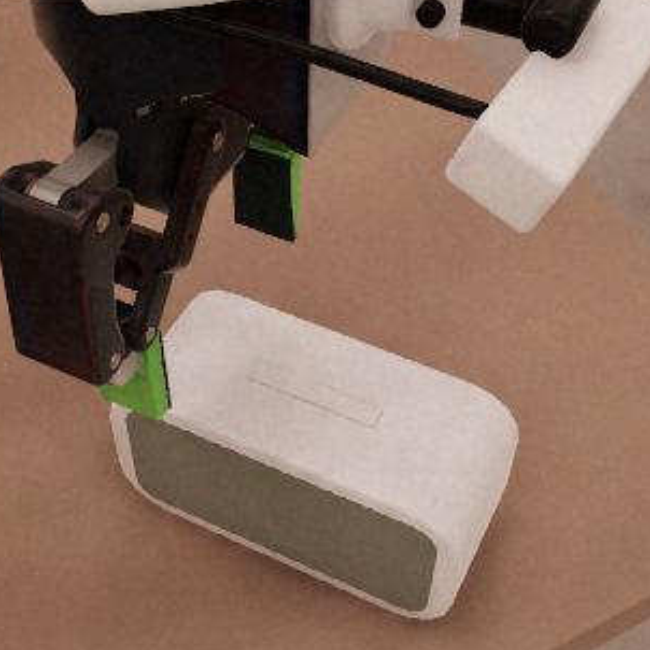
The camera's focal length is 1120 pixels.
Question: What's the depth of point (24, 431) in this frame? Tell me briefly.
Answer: 462 millimetres from the camera.

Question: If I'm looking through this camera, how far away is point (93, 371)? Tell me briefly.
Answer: Roughly 292 millimetres.

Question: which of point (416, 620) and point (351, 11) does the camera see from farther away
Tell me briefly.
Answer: Point (416, 620), by depth.

